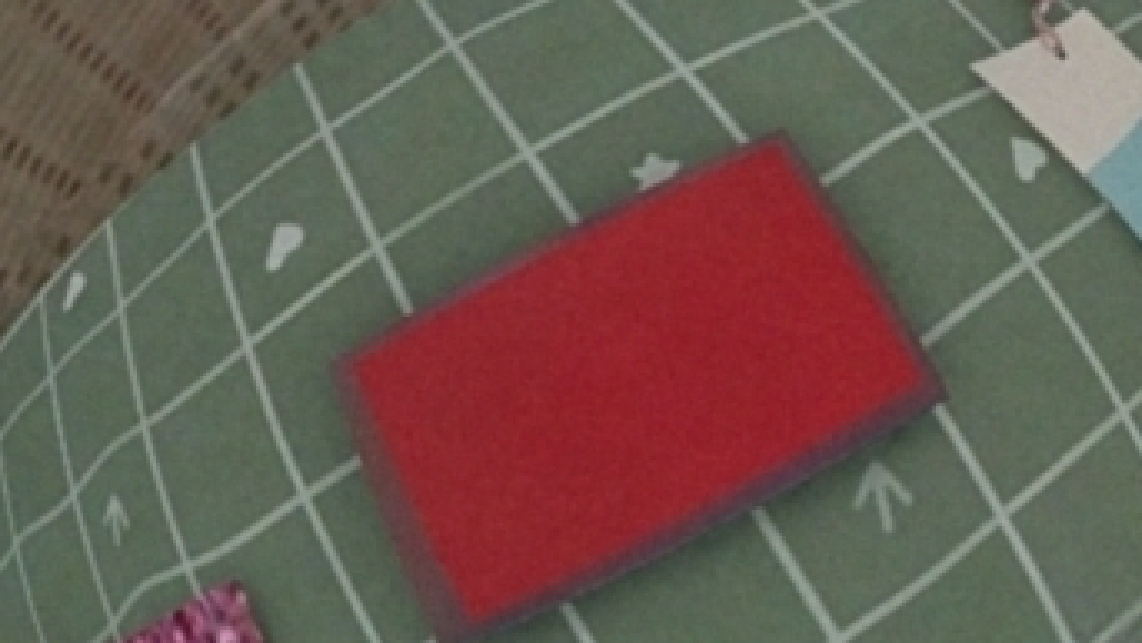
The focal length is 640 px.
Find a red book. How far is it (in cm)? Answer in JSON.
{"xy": [574, 424], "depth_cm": 12.9}
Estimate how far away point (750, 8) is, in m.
0.165
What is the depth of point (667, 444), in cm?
12.8
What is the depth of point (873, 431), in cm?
12.7
